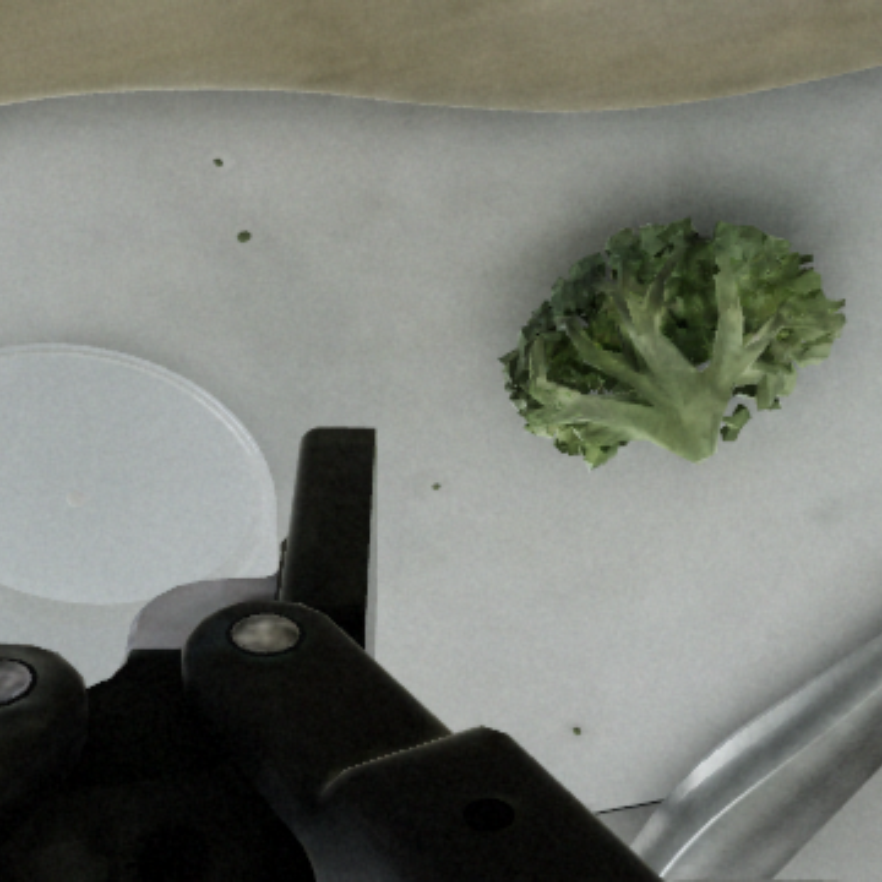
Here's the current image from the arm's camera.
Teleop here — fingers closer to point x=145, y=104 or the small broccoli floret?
The small broccoli floret
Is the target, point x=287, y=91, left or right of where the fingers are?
Left
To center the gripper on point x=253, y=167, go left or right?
Left
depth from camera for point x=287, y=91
About 20.4 cm
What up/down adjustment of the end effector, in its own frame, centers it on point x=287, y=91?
Up: 2.9 cm
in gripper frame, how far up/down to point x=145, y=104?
Up: 2.7 cm
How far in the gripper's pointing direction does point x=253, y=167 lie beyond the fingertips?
About 5.1 cm
